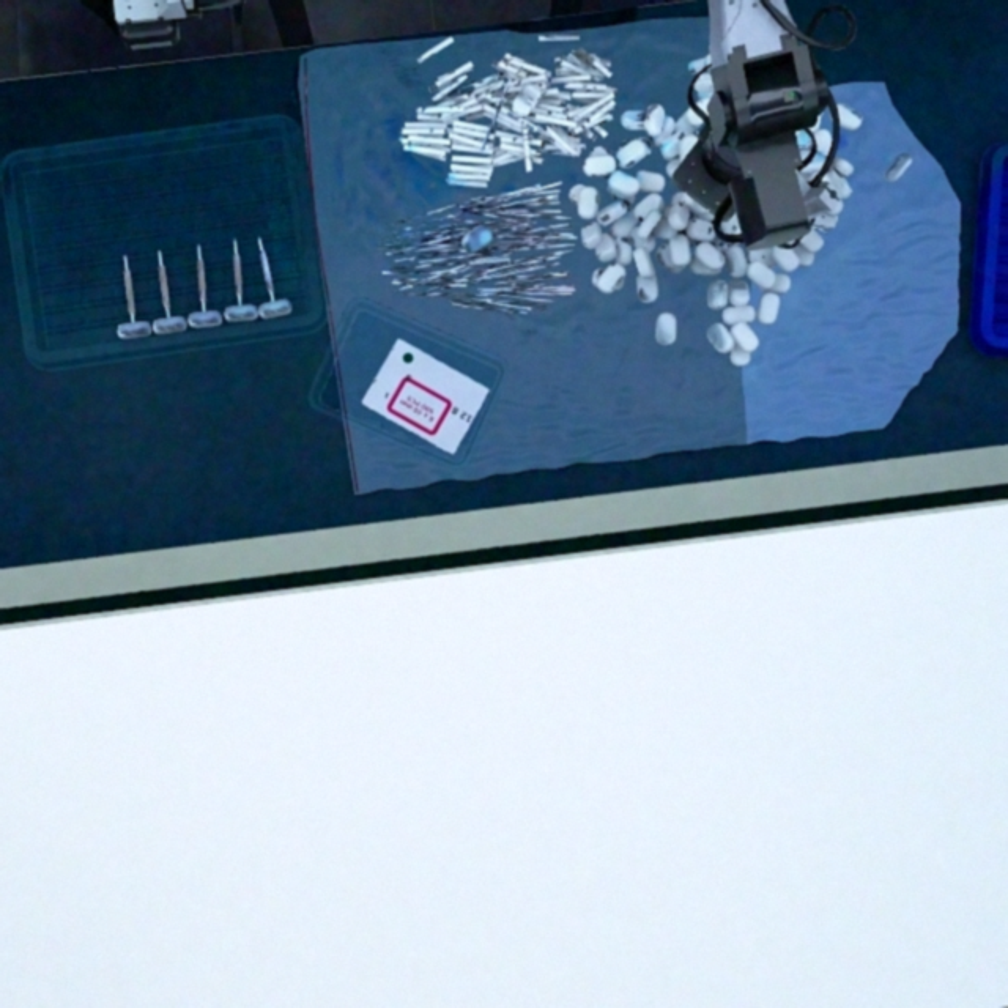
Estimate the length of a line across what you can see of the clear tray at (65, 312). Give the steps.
Physical span ≈ 30.2 cm
Edge pixels: (12, 263), (316, 220)
Span in the image = √((316 - 12)² + (263 - 220)²) = 307 px
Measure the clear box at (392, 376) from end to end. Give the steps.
Physical span ≈ 17.5 cm
Edge pixels: (327, 348), (489, 419)
Span in the image = √((489 - 327)² + (419 - 348)²) = 177 px
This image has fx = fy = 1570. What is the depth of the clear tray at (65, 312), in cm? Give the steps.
Depth = focal length · physical span / span in the image = 1570 · 30.2 / 307 = 154.4 cm
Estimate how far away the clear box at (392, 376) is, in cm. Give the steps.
Depth = focal length · physical span / span in the image = 1570 · 17.5 / 177 = 155.2 cm
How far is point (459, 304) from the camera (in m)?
1.586
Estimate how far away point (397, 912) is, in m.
1.127
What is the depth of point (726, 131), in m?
1.255
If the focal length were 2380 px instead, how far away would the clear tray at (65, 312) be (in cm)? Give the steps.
Depth = focal length · physical span / span in the image = 2380 · 30.2 / 307 = 234.1 cm
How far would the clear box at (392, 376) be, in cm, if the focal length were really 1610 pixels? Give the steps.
Depth = focal length · physical span / span in the image = 1610 · 17.5 / 177 = 159.2 cm
